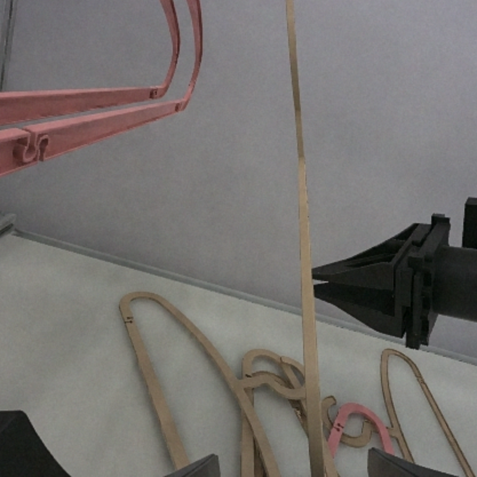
### How far apart are the jaw tips and the point at x=278, y=437?
A. 73.2cm
B. 33.6cm
B.

### tool tip to the beige hanger at x=308, y=281, in tool frame
A. 0.7cm right, 5.8cm down and 3.7cm forward
B. 0.7cm right, 5.8cm up and 3.7cm forward
B.

### Distance from the end of the fingers to the pink hanger at x=333, y=443, please.
A. 35.7cm
B. 17.5cm
A.

### Does the end effector need a leftward or rightward shift to align with the point at x=325, y=411?
A. left
B. right
B.

### What is the remaining forward travel for the fingers to reach the point at x=325, y=411?
A. 29.3cm
B. 16.1cm
C. 53.2cm
A.

